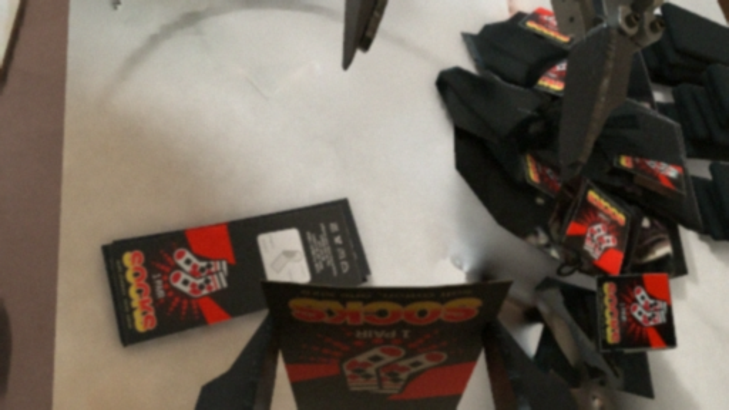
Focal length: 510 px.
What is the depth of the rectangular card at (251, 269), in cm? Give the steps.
Real size ≈ 16.4 cm
Edges: (118, 296), (353, 249)
Apparent size = √((353 - 118)² + (296 - 249)²) = 240 px
Distance = focal length × real size / apparent size = 510 × 16.4 / 240 = 34.9 cm
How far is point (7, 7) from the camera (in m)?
0.861
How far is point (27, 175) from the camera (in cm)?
79.7
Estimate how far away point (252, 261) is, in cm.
35.4
